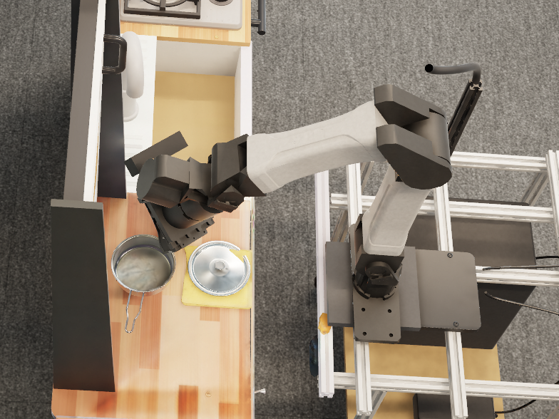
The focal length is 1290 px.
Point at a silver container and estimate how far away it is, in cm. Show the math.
Location: (140, 267)
Edge pixels: (111, 261), (154, 294)
Size in pixels = √((154 − 111)² + (294 − 261)²) = 54 px
Real size ≈ 8.0 cm
Depth = focal length × real size ÷ size in pixels = 1290 × 8.0 ÷ 54 = 191.1 cm
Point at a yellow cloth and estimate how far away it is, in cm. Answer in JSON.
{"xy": [196, 297], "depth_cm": 196.8}
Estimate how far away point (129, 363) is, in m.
1.909
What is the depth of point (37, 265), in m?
2.567
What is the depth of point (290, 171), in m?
1.667
